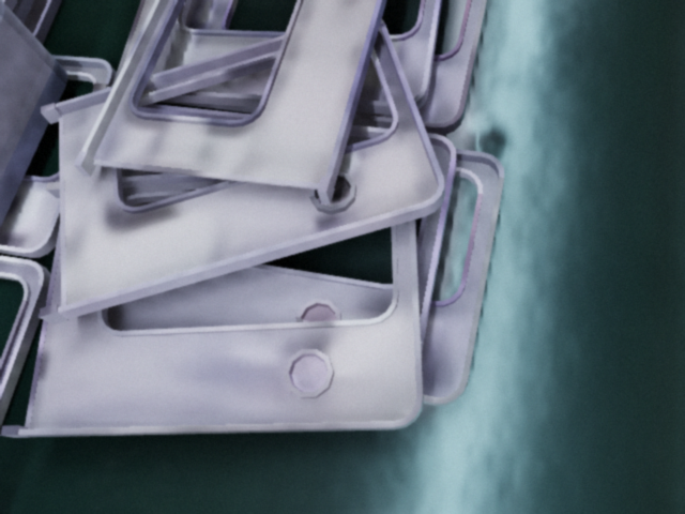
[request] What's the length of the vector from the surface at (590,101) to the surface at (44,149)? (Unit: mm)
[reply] approximately 163 mm
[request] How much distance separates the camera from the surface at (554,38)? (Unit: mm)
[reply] approximately 186 mm
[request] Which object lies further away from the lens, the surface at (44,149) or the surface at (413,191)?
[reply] the surface at (44,149)
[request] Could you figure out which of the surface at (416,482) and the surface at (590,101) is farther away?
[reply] the surface at (590,101)
